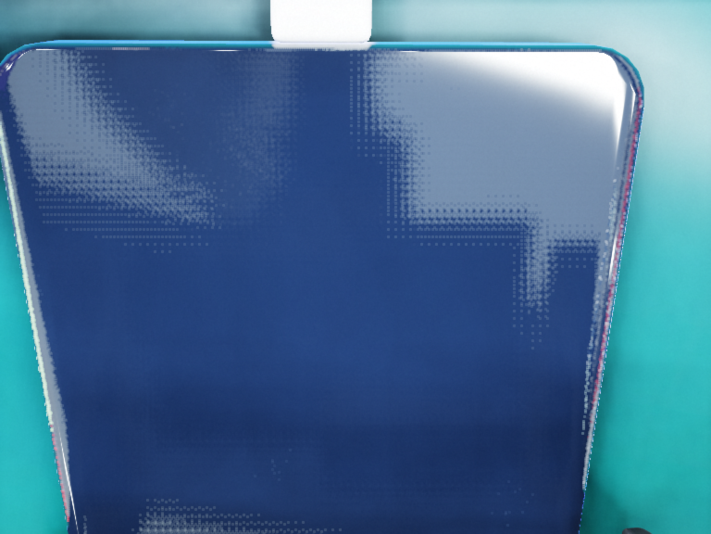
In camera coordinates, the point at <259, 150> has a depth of 8 cm.
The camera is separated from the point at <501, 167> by 8 cm.
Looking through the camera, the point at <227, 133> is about 8 cm away.
